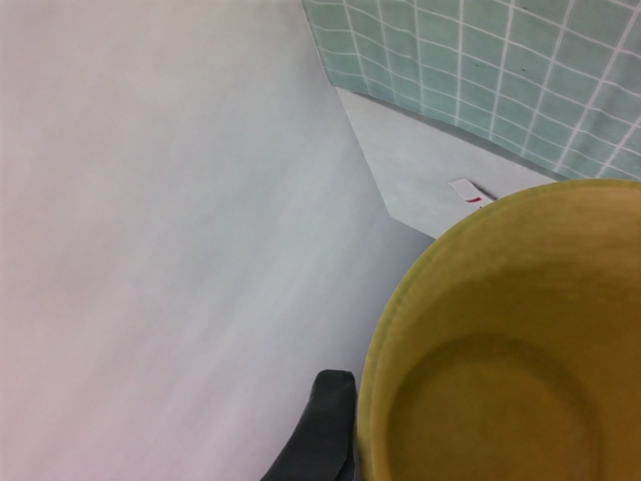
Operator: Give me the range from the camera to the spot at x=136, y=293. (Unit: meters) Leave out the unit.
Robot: 0.610
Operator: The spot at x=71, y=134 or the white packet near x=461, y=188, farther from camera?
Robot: white packet near x=461, y=188
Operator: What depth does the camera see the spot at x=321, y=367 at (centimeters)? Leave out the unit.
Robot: 184.2
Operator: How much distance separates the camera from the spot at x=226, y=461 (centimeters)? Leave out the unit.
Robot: 131.2
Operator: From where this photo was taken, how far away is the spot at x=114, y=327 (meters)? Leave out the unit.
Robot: 0.605
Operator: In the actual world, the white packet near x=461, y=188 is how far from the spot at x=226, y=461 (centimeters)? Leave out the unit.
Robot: 76.7
